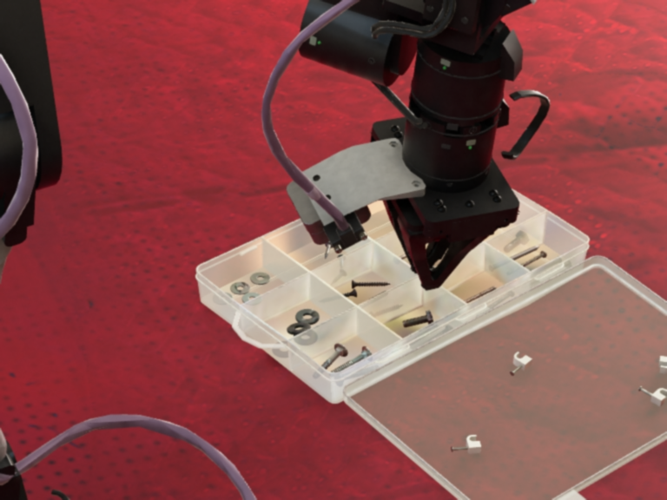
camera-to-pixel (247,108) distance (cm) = 182
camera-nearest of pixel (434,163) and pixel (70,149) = pixel (434,163)
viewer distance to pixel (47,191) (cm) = 173
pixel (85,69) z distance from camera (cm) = 187
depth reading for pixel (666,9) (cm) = 195
